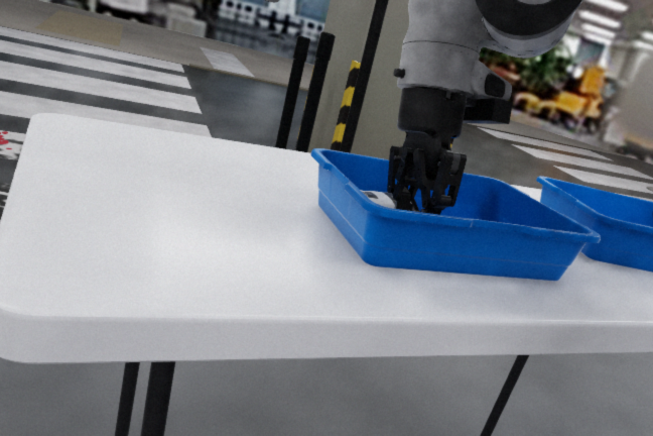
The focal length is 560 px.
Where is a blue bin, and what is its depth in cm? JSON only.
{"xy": [504, 213], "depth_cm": 84.6}
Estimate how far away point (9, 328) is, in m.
0.376
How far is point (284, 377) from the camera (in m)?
1.705
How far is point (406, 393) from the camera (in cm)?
179.3
